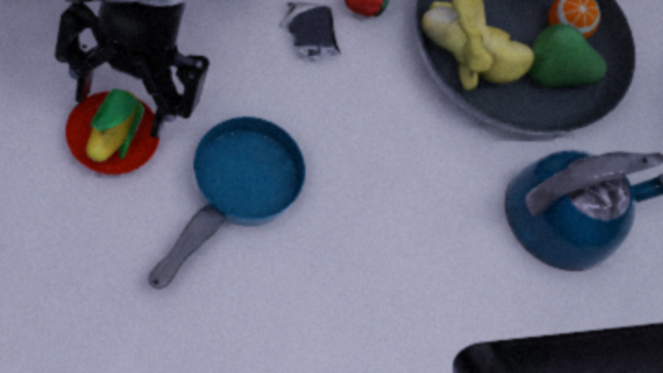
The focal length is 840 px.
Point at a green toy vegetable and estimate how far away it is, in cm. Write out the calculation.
Location: (566, 64)
Edge pixels: (567, 24), (567, 85)
Size in pixels = 85 - 24 = 61 px
True size ≈ 6.6 cm
Distance = focal length × true size / size in pixels = 840 × 6.6 / 61 = 90.9 cm
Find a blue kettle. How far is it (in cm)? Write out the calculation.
Location: (550, 232)
Edge pixels: (588, 152), (588, 269)
Size in pixels = 269 - 152 = 117 px
True size ≈ 11.8 cm
Distance = focal length × true size / size in pixels = 840 × 11.8 / 117 = 84.7 cm
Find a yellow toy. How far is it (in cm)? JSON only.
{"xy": [493, 50], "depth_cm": 90.6}
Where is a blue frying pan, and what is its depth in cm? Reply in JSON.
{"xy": [245, 189], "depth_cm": 86.4}
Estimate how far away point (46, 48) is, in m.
0.914
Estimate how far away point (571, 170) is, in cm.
78.6
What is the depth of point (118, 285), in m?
0.813
